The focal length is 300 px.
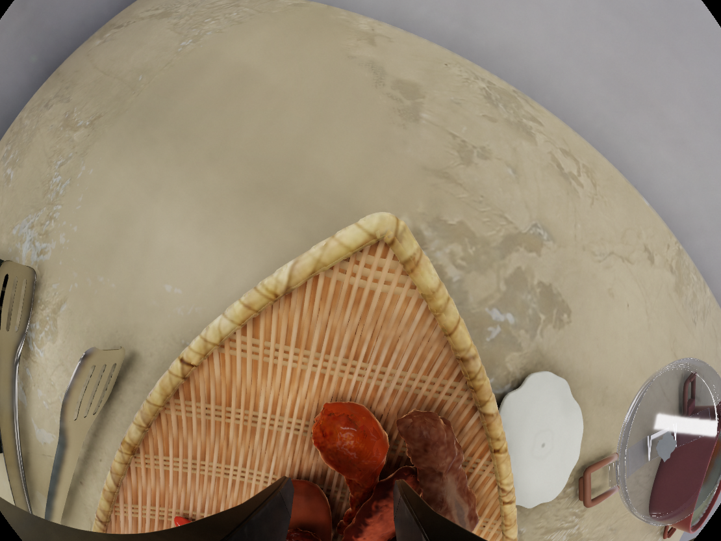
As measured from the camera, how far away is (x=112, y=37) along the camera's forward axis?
187 millimetres

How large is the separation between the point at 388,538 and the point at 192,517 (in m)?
0.10

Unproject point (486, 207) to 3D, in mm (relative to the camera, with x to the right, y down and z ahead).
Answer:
(80, -39, 175)

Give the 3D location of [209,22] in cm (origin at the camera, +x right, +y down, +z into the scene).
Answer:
(-15.0, -24.5, 19.7)

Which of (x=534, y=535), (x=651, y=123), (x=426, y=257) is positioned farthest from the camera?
(x=651, y=123)

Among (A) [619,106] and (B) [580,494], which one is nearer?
(B) [580,494]

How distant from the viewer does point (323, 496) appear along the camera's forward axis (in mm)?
115

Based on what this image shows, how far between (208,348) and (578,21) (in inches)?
12.03

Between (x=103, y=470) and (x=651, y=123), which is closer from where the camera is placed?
(x=103, y=470)

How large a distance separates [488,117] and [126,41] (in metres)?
0.38

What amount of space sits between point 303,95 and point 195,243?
0.404 feet

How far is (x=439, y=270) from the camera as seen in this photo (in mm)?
162

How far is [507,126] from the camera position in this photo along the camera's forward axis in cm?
19.7

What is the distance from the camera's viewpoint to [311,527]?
0.344 ft

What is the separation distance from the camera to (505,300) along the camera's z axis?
16.2 centimetres

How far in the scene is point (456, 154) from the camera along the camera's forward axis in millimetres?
183

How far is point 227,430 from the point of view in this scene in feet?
0.39
